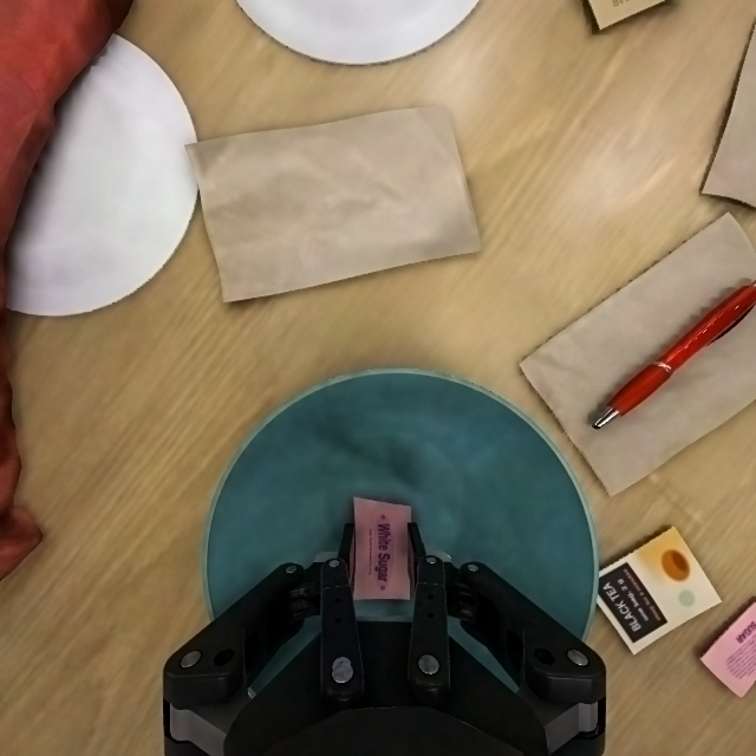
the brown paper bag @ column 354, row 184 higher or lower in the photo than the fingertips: higher
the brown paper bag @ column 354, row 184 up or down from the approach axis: up
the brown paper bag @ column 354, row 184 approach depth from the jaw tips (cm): 0.6
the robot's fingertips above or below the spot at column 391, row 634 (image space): above
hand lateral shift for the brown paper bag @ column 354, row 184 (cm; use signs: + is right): -1.7
